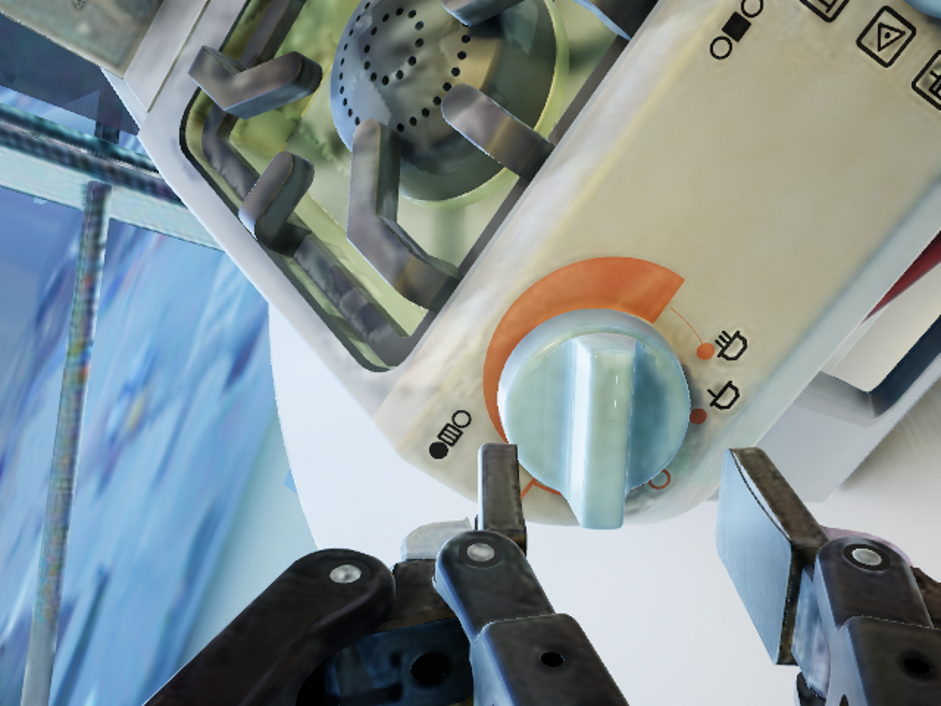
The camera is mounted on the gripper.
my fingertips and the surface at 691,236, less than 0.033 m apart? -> nope
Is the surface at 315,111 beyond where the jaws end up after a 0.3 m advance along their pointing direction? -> nope
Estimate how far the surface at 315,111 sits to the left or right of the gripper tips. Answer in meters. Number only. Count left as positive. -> 0.078
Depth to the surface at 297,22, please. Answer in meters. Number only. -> 0.264
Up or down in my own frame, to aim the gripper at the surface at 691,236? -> up
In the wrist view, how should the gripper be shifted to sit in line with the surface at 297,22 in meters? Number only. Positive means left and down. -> [0.080, -0.091]
